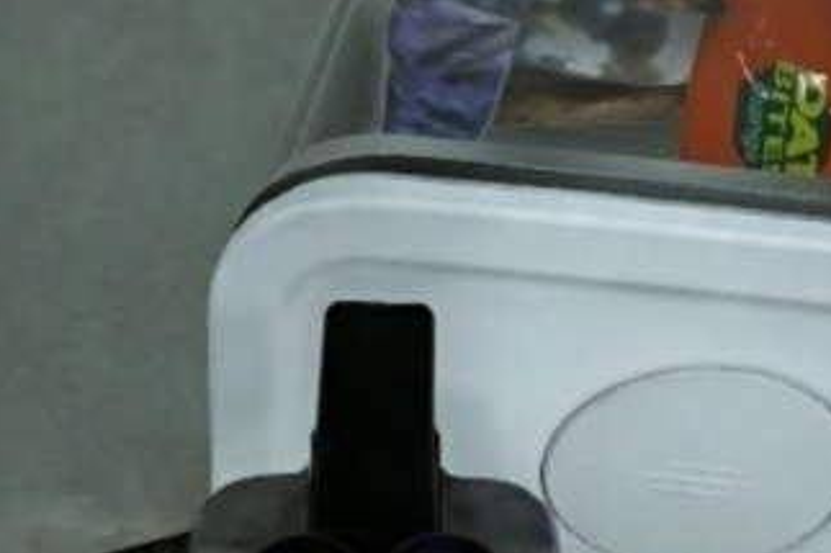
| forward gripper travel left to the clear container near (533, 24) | 7.9 centimeters. |
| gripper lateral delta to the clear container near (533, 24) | Right 2.7 centimeters. |
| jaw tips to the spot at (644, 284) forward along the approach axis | 2.0 centimeters. |
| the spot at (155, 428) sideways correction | Left 8.6 centimeters. |
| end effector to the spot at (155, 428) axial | 20.6 centimeters. |
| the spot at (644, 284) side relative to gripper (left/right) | Right. |
